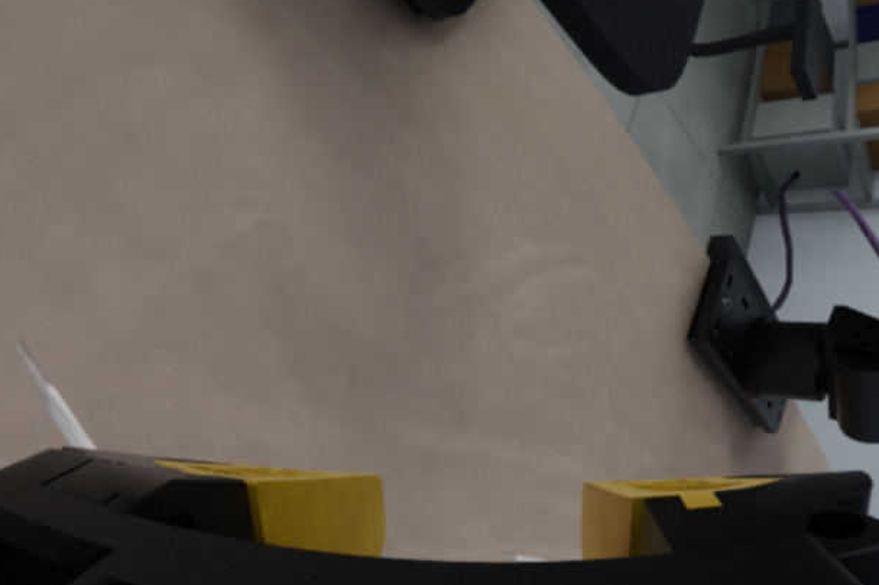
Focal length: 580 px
For the fingers to line up with the tube at pixel 39,380, the hand should shift 13.3cm to the left.
For the fingers to line up with the surface at 114,39, the hand should shift 12.4cm to the left.
In the tool frame, the up-or-down offset from the tool line to the tube at pixel 39,380 is 1.4cm up.
Along the tool axis, the tube at pixel 39,380 sits beyond the tool tip by 1.4cm.
